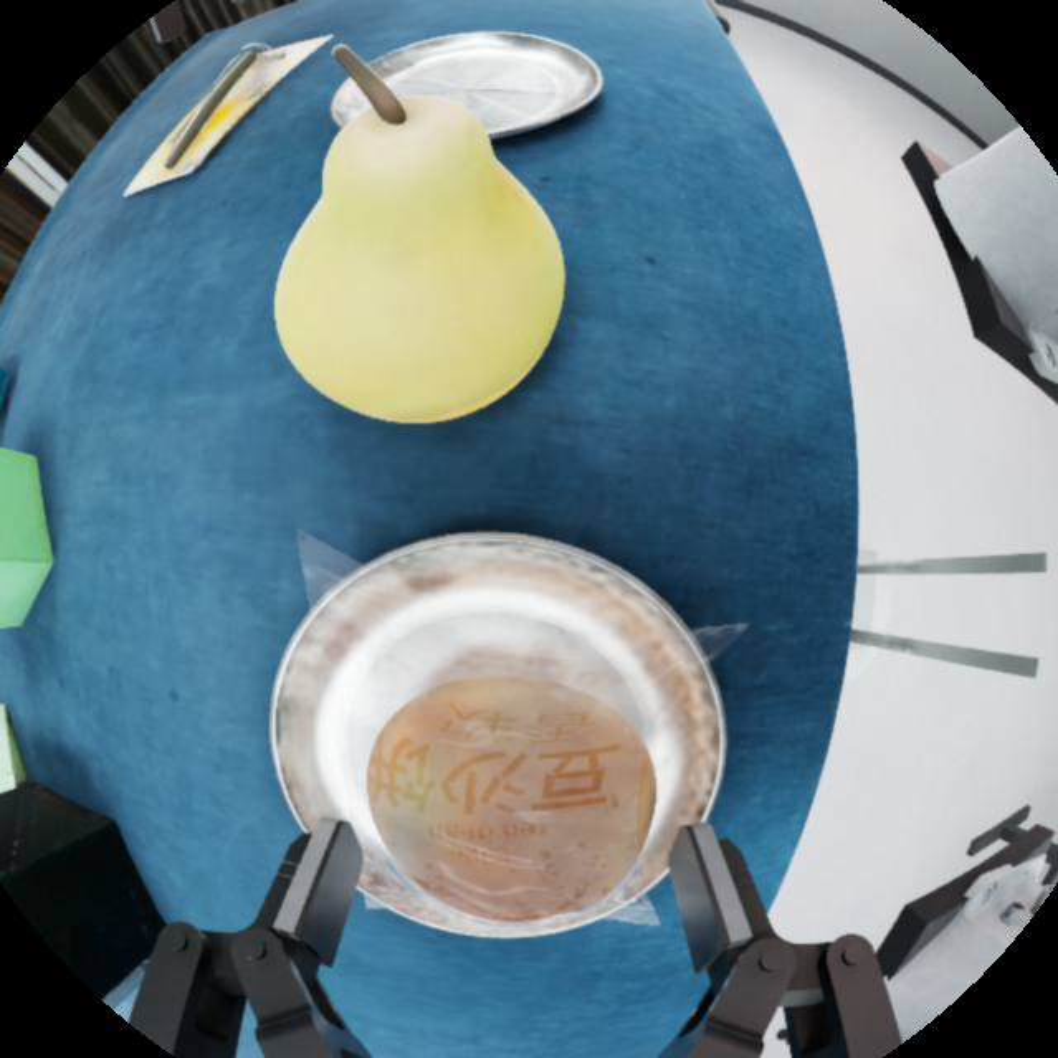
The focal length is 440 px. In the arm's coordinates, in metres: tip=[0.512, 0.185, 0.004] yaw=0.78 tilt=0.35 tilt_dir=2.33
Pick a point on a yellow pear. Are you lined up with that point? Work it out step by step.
Yellow pear: pixel (384, 311)
Where the gripper would land: (516, 801)
Offset right in the picture ≈ -0.023 m
Offset up in the picture ≈ 0.120 m
Picture right, in the arm's axes = (cos(yaw), sin(yaw)) = (cos(0.78), sin(0.78)) = (0.711, 0.703)
Picture up, in the arm's axes = (-sin(yaw), cos(yaw)) = (-0.703, 0.711)
Move = offset right × picture right + offset up × picture up = -0.023 × (0.711, 0.703) + 0.120 × (-0.703, 0.711) = (-0.101, 0.069) m
Goal = tip + move = (0.512, 0.185) + (-0.101, 0.069) = (0.411, 0.254) m
Distance to move = √((-0.101)² + 0.069²) = 0.122 m
Lined up (within 0.02 m)? 0.122 ≥ 0.02, so no
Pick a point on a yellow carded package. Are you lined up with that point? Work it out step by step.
Yellow carded package: pixel (194, 161)
Where the gripper would land: (516, 801)
Offset right in the picture ≈ -0.196 m
Offset up in the picture ≈ 0.305 m
Picture right, in the arm's axes = (cos(yaw), sin(yaw)) = (cos(0.78), sin(0.78)) = (0.711, 0.703)
Picture up, in the arm's axes = (-sin(yaw), cos(yaw)) = (-0.703, 0.711)
Move = offset right × picture right + offset up × picture up = -0.196 × (0.711, 0.703) + 0.305 × (-0.703, 0.711) = (-0.354, 0.079) m
Goal = tip + move = (0.512, 0.185) + (-0.354, 0.079) = (0.158, 0.264) m
Distance to move = √((-0.354)² + 0.079²) = 0.363 m
Lined up (within 0.02 m)? 0.363 ≥ 0.02, so no
